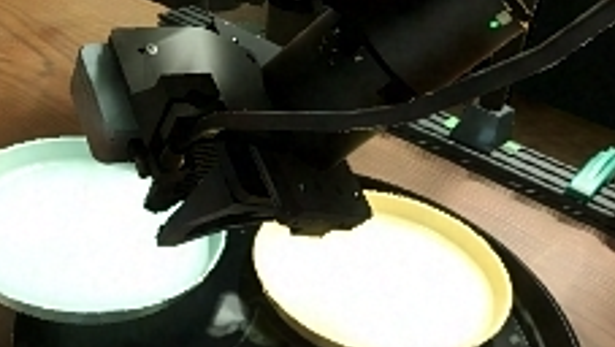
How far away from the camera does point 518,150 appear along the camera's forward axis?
0.695 meters

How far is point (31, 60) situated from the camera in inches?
29.82

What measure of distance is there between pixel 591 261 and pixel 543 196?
87mm

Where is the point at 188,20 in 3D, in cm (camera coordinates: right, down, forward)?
(-15.6, -19.9, 88.1)

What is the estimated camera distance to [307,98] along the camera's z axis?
27.9 centimetres

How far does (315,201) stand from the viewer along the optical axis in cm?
28.2

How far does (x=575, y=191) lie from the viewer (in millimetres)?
615

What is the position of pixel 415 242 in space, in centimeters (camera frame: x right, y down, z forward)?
(8.7, 5.6, 54.8)

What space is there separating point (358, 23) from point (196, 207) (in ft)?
0.363

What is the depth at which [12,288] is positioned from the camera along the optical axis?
41.2 cm

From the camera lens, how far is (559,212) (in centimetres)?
63.2

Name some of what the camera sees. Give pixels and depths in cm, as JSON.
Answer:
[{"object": "yellow plate", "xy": [418, 253], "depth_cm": 53.6}]

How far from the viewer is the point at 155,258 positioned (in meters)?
0.466

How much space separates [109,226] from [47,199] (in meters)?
0.051

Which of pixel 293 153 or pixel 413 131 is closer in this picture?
pixel 293 153

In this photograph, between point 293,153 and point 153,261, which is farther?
point 153,261

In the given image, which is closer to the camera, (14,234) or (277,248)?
(14,234)

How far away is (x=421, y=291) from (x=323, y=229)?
0.713ft
